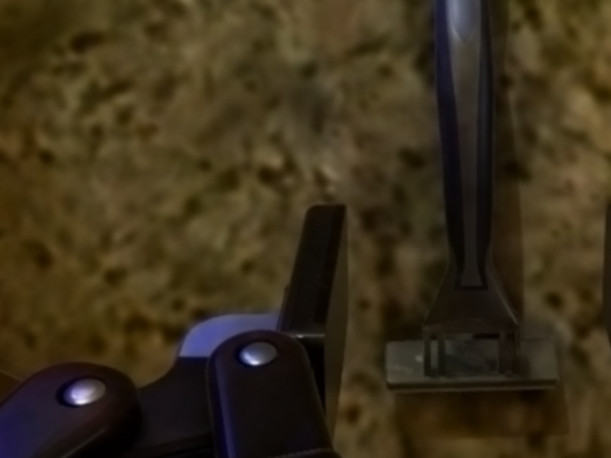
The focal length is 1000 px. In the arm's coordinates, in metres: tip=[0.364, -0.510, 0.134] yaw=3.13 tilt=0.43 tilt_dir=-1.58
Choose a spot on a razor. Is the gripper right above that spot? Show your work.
Razor: at (473, 362)
Going straight down, the gripper lands at: (465, 226)
Offset right in the image: about 0.002 m
Offset up in the image: about -0.032 m
Image right, in the arm's axes = (cos(yaw), sin(yaw)) = (cos(3.13), sin(3.13)) = (-1.000, 0.012)
Image up, in the arm's axes = (-sin(yaw), cos(yaw)) = (-0.012, -1.000)
Move = offset right * image right + offset up * image up = 0.002 * (-1.000, 0.012) + (-0.032) * (-0.012, -1.000) = (-0.002, 0.032) m
New position = tip + move = (0.364, -0.510) + (-0.002, 0.032) = (0.362, -0.478) m
Length of the move = sqrt((-0.002)^2 + 0.032^2) = 0.032 m
Lined up (within 0.02 m)? 0.032 >= 0.02, so no
